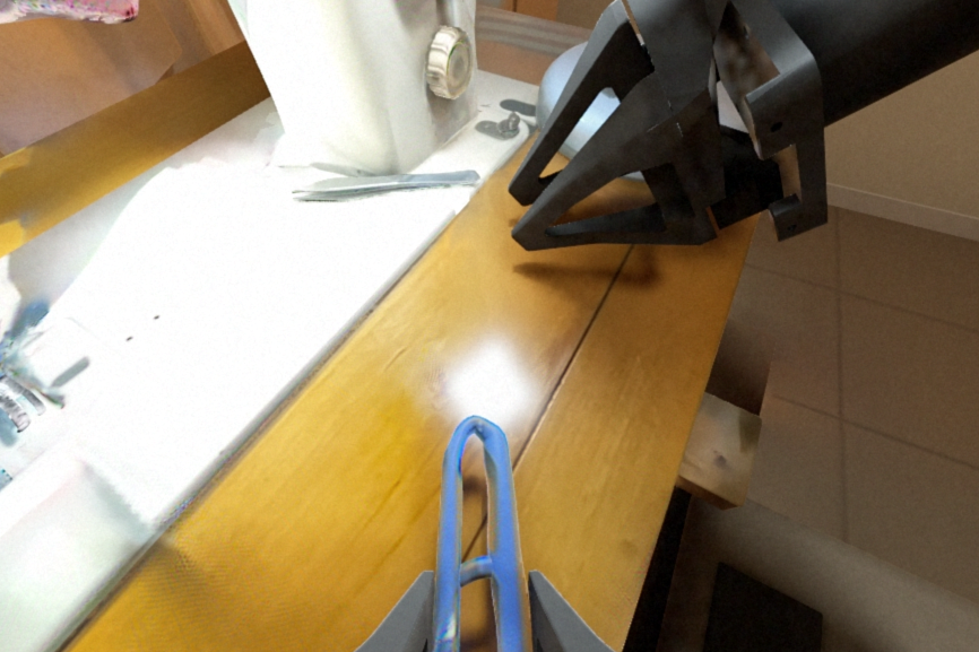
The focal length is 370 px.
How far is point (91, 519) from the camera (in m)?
0.127
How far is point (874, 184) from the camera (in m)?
1.244
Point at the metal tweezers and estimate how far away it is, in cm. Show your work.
Position in the image: (358, 185)
Edges: (291, 191), (480, 181)
Size in pixels = √((480 - 291)² + (191 - 181)²) = 189 px
True size ≈ 10.4 cm
Distance from the camera = focal length × true size / size in pixels = 370 × 10.4 / 189 = 20.4 cm
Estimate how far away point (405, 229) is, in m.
0.197
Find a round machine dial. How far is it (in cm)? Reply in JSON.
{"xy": [448, 74], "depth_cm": 19.4}
